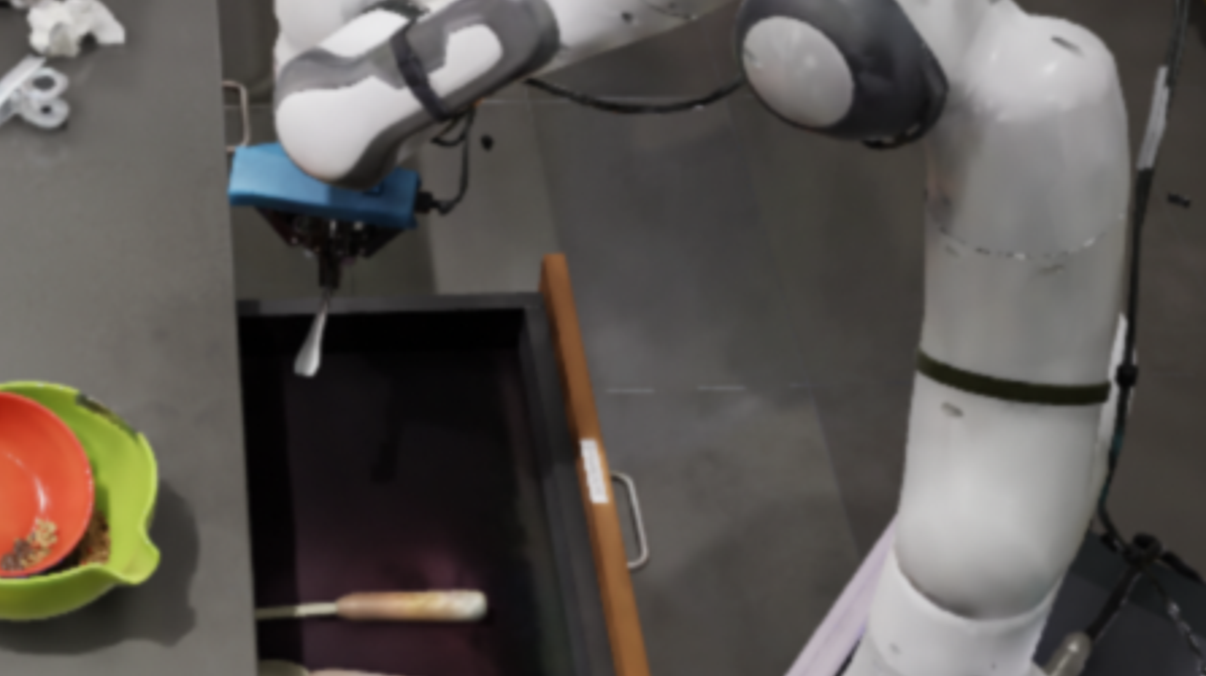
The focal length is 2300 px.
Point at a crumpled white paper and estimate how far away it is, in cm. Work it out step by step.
Pixel: (66, 36)
Edge pixels: (29, 35), (113, 18)
Span in the image = √((113 - 29)² + (35 - 18)²) = 86 px
Real span ≈ 8.2 cm
Depth = focal length · real span / span in the image = 2300 · 8.2 / 86 = 219.3 cm
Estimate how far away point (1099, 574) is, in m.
1.824
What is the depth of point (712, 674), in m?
2.774
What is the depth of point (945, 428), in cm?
135.0
